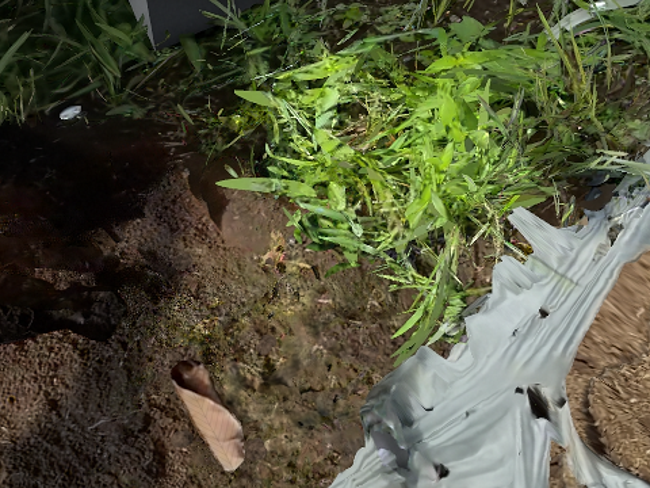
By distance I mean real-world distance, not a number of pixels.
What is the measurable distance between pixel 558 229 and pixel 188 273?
0.897ft

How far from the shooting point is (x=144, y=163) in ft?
6.531

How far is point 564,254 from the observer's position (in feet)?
6.145

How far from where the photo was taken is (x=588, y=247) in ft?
6.159

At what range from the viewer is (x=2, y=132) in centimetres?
208.5

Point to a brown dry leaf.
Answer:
(195,381)

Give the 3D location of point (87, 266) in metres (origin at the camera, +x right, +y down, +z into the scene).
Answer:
(-0.176, 0.017, 1.930)

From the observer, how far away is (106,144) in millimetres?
2021

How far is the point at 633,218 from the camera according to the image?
6.189 ft

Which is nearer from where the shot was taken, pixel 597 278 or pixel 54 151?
pixel 597 278

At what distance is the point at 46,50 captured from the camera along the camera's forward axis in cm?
216.0

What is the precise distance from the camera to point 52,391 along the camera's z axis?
1.875m

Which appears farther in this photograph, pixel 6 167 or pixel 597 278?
pixel 6 167

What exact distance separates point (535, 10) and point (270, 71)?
0.694ft

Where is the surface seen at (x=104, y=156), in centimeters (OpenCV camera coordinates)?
(-16.9, -6.7, 200.6)

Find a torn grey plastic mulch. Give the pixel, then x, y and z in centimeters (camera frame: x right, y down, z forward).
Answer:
[416, 422], at (6.3, 12.3, 180.8)

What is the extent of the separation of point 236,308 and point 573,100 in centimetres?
30.4

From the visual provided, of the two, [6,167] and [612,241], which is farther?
[6,167]

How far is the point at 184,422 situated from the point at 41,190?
24.2 centimetres
